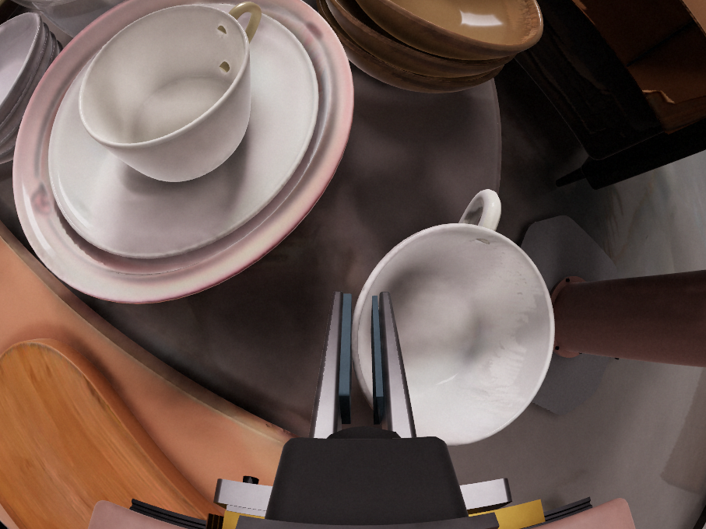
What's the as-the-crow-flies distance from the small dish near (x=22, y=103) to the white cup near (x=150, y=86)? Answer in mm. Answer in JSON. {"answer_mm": 99}
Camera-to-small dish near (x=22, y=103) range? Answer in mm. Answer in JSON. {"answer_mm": 107}
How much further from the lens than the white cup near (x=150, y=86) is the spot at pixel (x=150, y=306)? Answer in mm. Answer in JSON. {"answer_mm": 43}
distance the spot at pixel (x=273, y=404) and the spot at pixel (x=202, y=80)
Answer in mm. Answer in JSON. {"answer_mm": 182}
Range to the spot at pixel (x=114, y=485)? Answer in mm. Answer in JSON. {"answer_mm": 117}
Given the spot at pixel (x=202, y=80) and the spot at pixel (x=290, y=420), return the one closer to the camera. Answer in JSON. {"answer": "spot at pixel (x=202, y=80)"}
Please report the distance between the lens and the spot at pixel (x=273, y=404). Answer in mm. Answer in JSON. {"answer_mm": 177}
